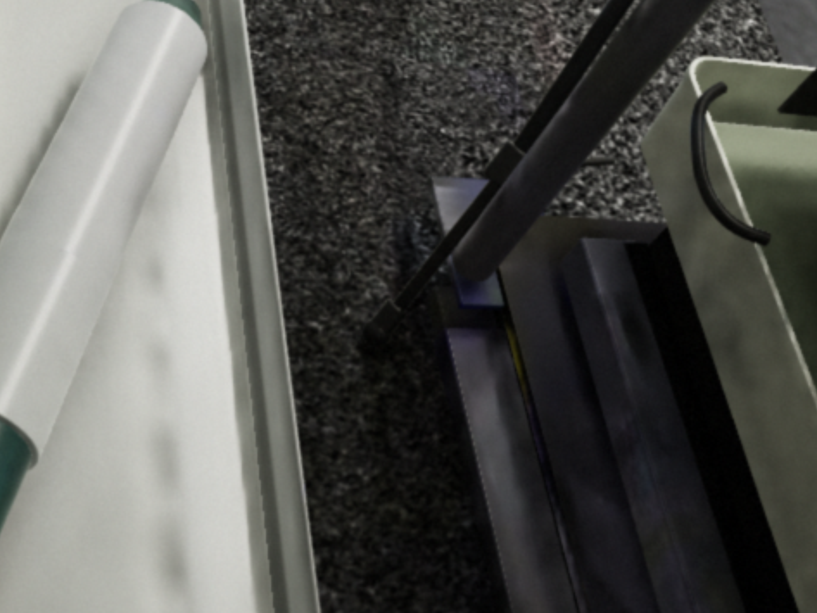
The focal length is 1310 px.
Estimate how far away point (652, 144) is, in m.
1.034
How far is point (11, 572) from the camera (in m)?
0.190
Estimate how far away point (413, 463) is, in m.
1.013
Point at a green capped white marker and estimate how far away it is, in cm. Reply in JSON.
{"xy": [25, 296], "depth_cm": 19.2}
